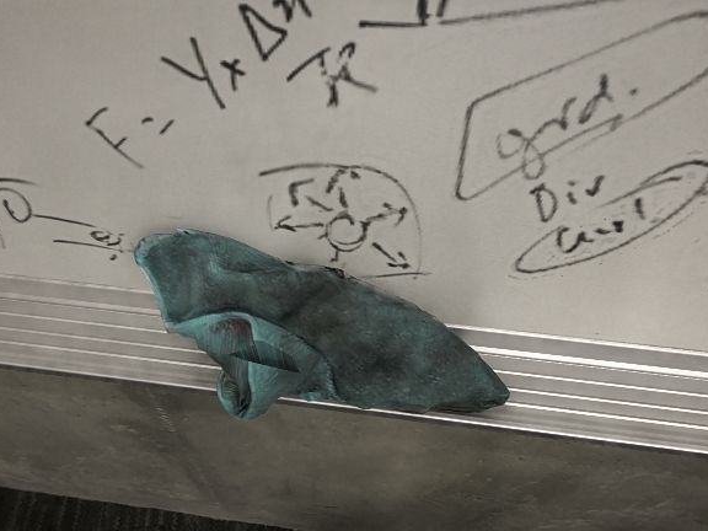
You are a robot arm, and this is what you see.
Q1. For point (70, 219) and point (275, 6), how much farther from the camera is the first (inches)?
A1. 4.2

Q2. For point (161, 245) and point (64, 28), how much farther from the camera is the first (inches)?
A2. 3.4

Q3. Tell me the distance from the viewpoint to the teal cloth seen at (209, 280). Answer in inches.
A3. 11.0

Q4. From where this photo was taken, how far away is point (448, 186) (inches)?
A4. 10.0

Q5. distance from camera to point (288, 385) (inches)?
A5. 10.8

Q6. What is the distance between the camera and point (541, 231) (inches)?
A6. 10.8

